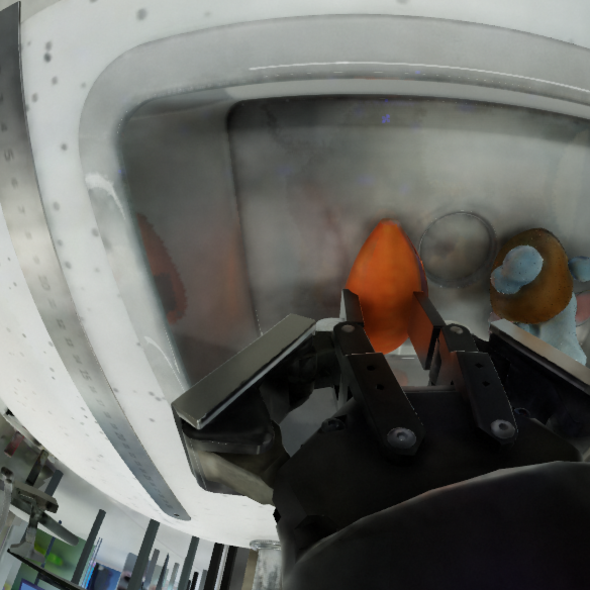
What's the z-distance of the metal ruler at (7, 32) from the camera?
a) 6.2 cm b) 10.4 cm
a)
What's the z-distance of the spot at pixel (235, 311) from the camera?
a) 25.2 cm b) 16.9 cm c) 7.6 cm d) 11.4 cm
b)
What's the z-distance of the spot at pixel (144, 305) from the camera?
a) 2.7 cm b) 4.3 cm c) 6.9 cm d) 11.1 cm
d)
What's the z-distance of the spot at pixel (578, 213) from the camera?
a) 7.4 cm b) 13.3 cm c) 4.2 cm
b)
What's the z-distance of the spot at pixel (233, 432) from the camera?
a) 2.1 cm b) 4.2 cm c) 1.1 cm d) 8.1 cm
d)
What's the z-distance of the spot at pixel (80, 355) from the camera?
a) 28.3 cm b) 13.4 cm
b)
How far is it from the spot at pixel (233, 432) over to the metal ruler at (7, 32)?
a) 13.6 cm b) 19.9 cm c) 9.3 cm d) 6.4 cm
a)
